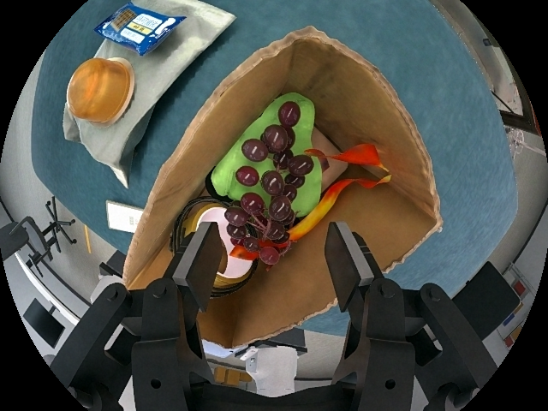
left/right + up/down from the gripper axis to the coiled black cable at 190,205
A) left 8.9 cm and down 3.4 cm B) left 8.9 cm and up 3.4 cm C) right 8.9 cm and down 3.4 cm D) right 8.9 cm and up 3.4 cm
A
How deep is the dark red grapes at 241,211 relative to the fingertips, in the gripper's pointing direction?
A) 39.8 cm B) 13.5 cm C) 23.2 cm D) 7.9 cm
D
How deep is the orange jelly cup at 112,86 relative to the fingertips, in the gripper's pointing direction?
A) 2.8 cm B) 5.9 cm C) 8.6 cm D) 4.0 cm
C
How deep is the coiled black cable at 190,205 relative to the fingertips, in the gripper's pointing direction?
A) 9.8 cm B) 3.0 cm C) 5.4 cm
A
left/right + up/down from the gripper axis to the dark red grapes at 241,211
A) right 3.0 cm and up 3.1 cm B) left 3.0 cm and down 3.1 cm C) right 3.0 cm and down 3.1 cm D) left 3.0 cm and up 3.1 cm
B
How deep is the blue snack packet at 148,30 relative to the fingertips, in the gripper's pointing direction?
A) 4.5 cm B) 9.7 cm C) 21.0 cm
B
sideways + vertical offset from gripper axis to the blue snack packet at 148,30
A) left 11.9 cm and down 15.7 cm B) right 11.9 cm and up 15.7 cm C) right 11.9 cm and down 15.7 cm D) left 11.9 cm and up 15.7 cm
D
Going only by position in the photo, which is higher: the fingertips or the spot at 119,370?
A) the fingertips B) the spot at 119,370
A
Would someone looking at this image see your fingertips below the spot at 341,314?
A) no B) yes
A
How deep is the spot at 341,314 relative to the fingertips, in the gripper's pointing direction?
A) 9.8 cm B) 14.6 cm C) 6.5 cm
B
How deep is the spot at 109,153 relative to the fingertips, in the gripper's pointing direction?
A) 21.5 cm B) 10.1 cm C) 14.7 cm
B
